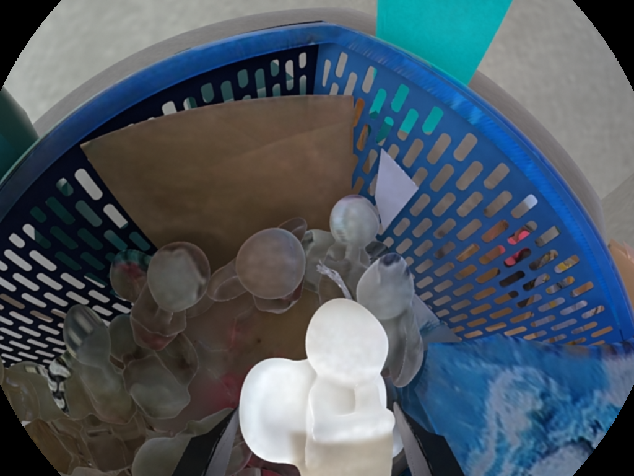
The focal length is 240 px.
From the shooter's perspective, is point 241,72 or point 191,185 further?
point 241,72

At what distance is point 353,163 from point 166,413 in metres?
0.27

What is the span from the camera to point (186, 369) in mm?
170

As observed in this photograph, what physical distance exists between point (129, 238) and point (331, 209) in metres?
0.18

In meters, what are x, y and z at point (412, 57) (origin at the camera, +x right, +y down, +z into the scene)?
(0.064, -0.121, 0.121)

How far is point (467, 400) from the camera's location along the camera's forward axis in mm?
123

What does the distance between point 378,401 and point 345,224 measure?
5.57 inches

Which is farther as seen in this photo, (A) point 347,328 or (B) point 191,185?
(B) point 191,185

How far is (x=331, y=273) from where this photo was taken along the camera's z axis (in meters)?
0.14

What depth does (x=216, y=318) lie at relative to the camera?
21.1 cm

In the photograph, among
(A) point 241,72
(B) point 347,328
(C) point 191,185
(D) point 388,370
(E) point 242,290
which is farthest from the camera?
(A) point 241,72

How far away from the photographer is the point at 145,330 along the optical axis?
0.474 ft

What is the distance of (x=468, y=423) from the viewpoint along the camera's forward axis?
0.354 feet

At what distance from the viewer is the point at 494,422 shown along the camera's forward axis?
9.4 centimetres

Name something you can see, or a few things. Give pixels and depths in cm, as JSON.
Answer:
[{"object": "blue plastic basket", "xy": [279, 157], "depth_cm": 16.0}]

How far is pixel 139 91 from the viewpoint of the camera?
9.0cm

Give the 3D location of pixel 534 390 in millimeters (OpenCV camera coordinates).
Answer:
(142, 100, 88)

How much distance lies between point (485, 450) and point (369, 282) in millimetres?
152
